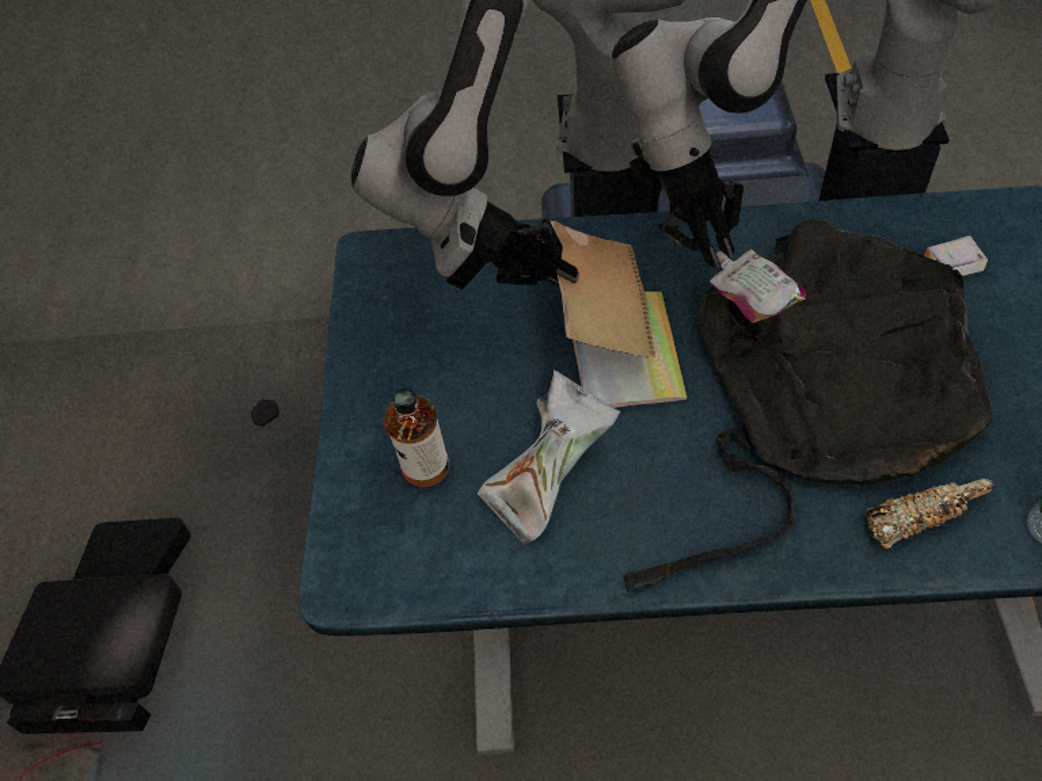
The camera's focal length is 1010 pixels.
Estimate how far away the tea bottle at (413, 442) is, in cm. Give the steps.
Actual size ≈ 6.3 cm
Edges: (394, 448), (440, 434)
Apparent size = √((440 - 394)² + (448 - 434)²) = 48 px
Distance from the camera = focal length · actual size / apparent size = 1010 · 6.3 / 48 = 132.6 cm
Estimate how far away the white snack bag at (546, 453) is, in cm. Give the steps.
Actual size ≈ 21.4 cm
Edges: (503, 521), (587, 391)
Apparent size = √((587 - 503)² + (521 - 391)²) = 155 px
Distance from the camera = focal length · actual size / apparent size = 1010 · 21.4 / 155 = 139.4 cm
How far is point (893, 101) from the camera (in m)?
1.697
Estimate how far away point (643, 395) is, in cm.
148.0
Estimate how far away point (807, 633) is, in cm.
203.3
